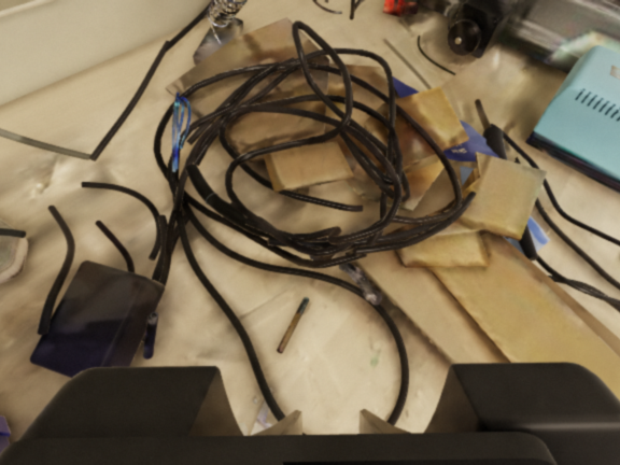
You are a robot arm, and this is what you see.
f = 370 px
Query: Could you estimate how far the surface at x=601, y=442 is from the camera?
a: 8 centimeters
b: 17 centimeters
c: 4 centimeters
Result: c
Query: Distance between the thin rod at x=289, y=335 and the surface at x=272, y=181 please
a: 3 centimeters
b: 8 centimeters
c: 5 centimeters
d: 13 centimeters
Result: d
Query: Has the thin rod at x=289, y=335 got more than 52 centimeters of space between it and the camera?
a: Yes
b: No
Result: b
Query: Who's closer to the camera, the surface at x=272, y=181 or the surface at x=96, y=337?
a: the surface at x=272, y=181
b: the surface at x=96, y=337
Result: b
